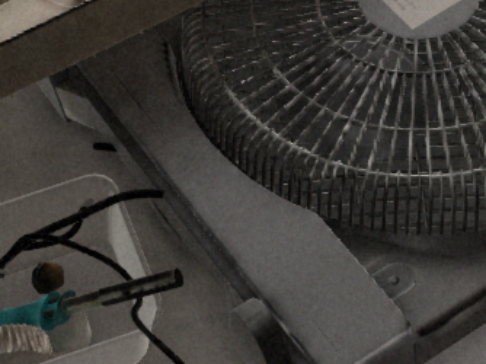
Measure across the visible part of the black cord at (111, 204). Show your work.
True size ≈ 8.1 cm
Endpoints: (42, 227), (159, 189)
Size in the image = √((159 − 42)² + (227 − 189)²) = 123 px
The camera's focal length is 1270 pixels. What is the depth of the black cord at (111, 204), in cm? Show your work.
Depth = focal length × true size / size in the image = 1270 × 8.1 / 123 = 83.6 cm
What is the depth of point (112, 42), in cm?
83.4
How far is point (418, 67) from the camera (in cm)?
89.4
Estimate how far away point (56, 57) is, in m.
0.822
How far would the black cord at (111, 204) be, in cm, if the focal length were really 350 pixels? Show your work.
Depth = focal length × true size / size in the image = 350 × 8.1 / 123 = 23.0 cm
